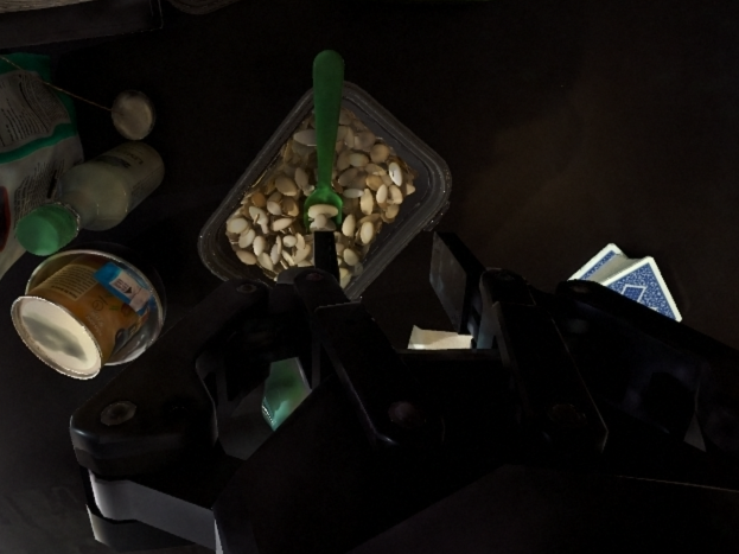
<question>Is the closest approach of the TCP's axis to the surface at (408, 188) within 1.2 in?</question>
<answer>no</answer>
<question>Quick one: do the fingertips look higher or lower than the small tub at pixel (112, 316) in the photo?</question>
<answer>In the photo, the fingertips appear higher than the small tub at pixel (112, 316).</answer>
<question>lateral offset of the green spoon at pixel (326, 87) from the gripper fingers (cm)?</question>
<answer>Lining my fingers up with the green spoon at pixel (326, 87) takes a sideways move of 1.5 cm to the left.</answer>
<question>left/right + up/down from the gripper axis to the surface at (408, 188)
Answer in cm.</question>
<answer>To center the surface at (408, 188) on the tool axis, the gripper moves 5.5 cm to the right and 2.8 cm down.</answer>
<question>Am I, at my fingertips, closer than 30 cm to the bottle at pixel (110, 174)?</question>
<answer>yes</answer>
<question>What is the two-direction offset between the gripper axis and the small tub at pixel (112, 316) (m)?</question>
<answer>To line the gripper up with the small tub at pixel (112, 316) in its own frame, it should move 0.184 m to the left and 0.120 m down.</answer>
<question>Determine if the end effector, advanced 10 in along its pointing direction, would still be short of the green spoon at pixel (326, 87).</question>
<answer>no</answer>
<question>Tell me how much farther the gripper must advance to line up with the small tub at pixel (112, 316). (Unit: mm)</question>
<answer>For the fingertips to be even with the small tub at pixel (112, 316), the arm must advance 152 mm.</answer>
